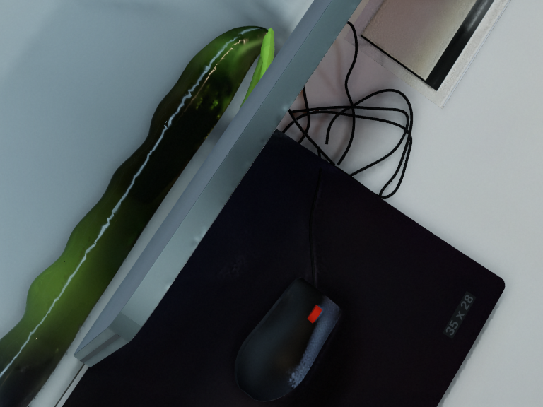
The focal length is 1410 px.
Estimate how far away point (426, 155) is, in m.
1.37
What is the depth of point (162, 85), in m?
1.32
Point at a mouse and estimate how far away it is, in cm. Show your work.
Position in the image: (258, 373)
Endpoints: (246, 393), (325, 295)
Apparent size = sqrt((325 - 246)**2 + (393 - 295)**2) = 126 px
Actual size ~ 11.5 cm
Depth = focal length * actual size / apparent size = 1410 * 11.5 / 126 = 128.7 cm
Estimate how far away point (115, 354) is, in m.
1.25
